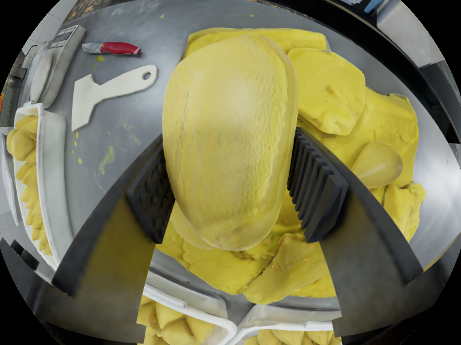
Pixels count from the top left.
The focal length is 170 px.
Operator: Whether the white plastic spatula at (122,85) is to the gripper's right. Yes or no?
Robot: no
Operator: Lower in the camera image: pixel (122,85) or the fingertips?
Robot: the fingertips
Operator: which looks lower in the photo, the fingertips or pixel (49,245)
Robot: pixel (49,245)
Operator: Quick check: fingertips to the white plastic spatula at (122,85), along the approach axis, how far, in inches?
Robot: 6.7 in
